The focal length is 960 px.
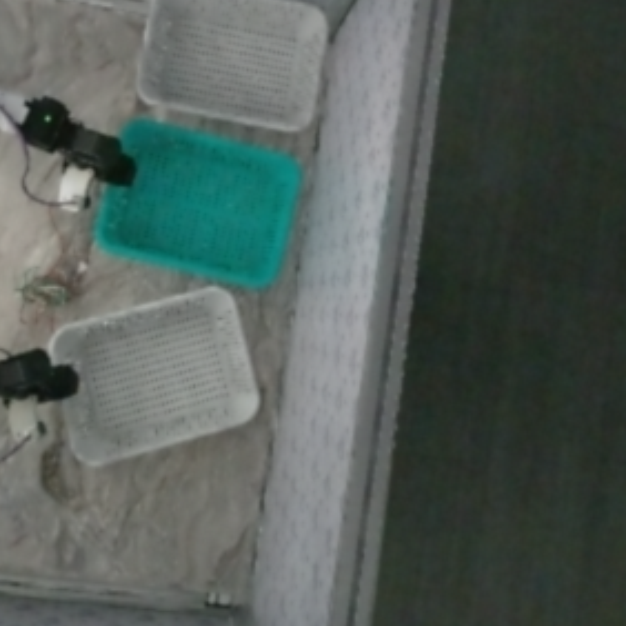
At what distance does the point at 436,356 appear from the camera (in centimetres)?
281.7

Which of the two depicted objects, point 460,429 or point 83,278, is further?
point 460,429

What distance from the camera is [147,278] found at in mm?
1923

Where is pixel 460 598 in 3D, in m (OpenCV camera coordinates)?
(0.420, 0.795, 2.833)

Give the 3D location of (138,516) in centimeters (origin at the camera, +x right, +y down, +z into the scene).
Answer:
(-33.5, 38.5, 192.8)

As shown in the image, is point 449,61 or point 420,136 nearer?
point 420,136

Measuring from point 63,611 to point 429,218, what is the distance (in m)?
1.464

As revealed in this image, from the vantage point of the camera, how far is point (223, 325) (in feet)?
6.254

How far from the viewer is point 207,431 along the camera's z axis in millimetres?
1834

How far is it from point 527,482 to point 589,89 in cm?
119.6

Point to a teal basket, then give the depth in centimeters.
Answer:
[194, 260], 189.0 centimeters

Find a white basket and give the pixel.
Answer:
(65, 340)

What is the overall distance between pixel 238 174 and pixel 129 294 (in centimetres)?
32.3

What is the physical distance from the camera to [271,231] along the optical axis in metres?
1.955

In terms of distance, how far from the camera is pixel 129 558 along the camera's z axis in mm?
1927

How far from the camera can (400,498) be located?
9.209 ft

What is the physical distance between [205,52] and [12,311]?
25.35 inches

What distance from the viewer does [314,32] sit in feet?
6.225

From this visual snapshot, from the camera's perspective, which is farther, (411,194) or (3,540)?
(3,540)
